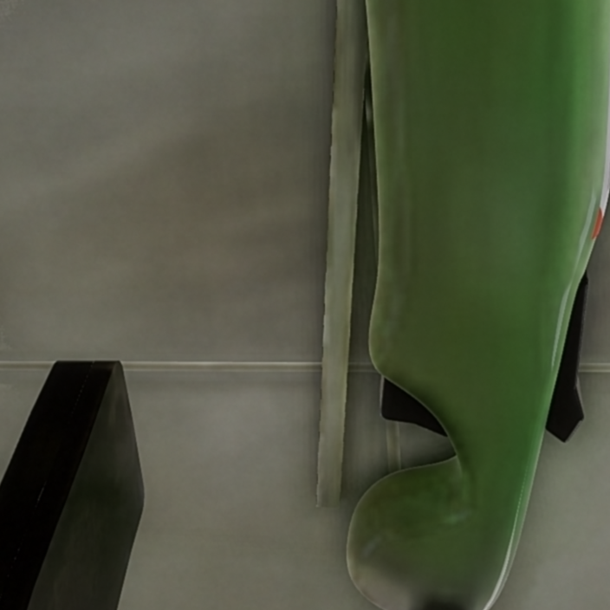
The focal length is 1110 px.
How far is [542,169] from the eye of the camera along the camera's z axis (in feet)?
0.56

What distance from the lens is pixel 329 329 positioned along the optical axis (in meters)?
0.22

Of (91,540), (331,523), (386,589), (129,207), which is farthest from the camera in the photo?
(331,523)

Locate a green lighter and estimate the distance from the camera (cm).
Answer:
(495, 198), 17.6 cm

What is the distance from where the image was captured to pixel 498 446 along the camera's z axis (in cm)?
20.8

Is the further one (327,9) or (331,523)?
(331,523)

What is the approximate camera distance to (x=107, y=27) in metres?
0.19

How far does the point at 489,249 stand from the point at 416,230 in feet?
0.04

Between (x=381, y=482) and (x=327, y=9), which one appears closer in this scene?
(x=327, y=9)

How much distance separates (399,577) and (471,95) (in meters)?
0.11

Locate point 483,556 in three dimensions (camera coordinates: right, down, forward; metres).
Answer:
(0.036, 0.051, 0.226)

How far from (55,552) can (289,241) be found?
0.383 feet

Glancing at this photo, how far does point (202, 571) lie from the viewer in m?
0.27

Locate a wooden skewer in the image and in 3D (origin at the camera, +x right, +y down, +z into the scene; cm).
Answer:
(331, 425), at (0.6, 2.5, 23.3)

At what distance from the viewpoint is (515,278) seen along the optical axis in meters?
0.18

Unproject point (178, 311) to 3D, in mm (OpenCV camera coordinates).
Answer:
(-25, 1, 223)

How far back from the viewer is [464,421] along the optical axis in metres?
0.20

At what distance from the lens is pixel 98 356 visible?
23.3cm
